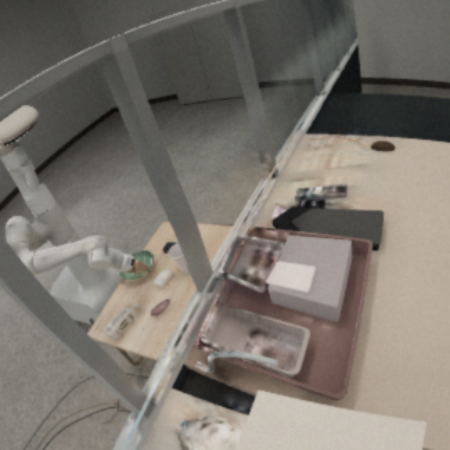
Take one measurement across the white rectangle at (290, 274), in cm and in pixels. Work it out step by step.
Real size ≈ 11.3 cm
Edge pixels: (271, 270), (312, 280)
Size in the image = sqrt((312 - 271)^2 + (280 - 270)^2) = 42 px
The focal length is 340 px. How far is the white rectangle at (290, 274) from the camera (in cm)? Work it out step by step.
Distance from the camera = focal length * real size / size in the image = 340 * 11.3 / 42 = 91.5 cm
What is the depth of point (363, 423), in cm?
48.2
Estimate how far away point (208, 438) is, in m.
0.673
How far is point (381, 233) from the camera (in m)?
0.988
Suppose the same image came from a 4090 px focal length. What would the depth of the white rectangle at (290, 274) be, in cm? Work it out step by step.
Distance from the camera = focal length * real size / size in the image = 4090 * 11.3 / 42 = 1100.4 cm
